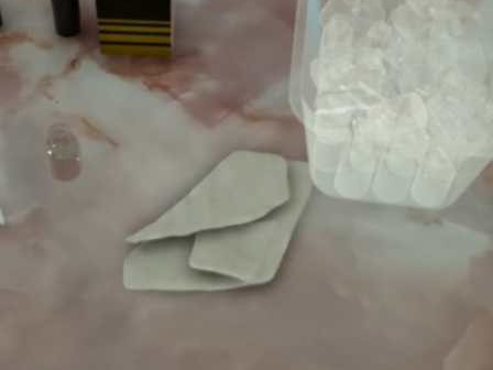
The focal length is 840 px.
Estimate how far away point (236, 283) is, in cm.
45.4
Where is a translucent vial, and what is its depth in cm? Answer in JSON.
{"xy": [422, 11], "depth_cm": 49.9}
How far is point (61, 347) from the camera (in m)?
0.433
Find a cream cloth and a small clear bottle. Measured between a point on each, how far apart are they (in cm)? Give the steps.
Cream cloth: at (255, 227), depth ~ 47.3 cm
Small clear bottle: at (68, 152), depth ~ 47.6 cm
Difference in the image plane ~ 11.5 cm
Depth difference = 47.6 - 47.3 = 0.3 cm
Total distance = sqrt(difference in the image plane**2 + depth difference**2) = sqrt(11.5**2 + 0.3**2) = 11.5 cm
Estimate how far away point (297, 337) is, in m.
0.441
